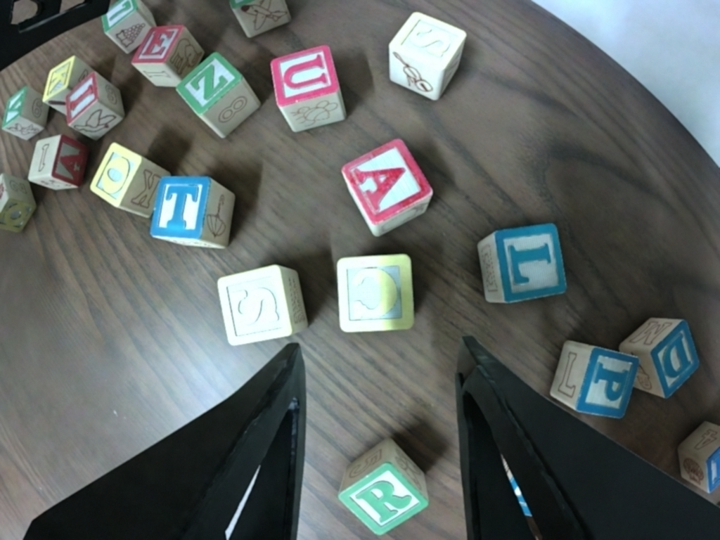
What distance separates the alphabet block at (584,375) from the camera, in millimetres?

The depth is 137 millimetres.

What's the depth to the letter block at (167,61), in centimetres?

16.7 centimetres from the camera.

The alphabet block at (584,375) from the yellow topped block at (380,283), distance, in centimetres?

Around 10.0 centimetres, point to point.

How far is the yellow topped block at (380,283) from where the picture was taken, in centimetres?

Maybe 14.6 centimetres.

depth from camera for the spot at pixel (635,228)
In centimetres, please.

The camera is 16.7 centimetres from the spot at pixel (635,228).

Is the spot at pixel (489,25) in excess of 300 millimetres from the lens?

No.

